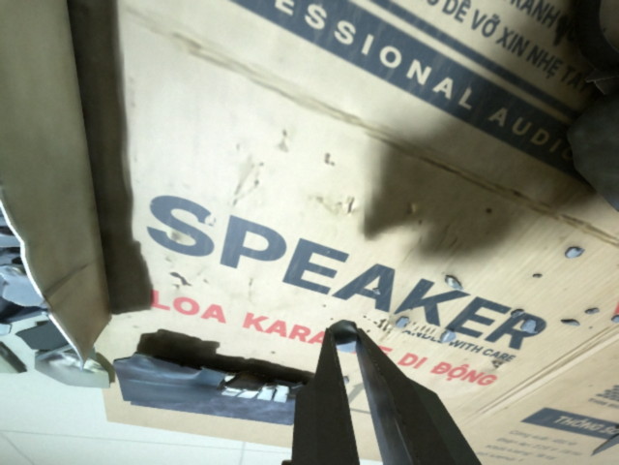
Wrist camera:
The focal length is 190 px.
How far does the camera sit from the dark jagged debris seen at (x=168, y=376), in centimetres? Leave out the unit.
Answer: 19.2
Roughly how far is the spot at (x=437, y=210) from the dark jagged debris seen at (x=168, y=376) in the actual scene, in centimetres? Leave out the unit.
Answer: 28.5
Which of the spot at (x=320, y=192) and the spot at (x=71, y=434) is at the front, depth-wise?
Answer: spot at (x=320, y=192)
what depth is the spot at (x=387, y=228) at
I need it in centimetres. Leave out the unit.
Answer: 15.0
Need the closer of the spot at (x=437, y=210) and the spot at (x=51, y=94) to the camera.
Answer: spot at (x=51, y=94)
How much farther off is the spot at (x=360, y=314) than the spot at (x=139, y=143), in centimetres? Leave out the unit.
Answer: 6.8
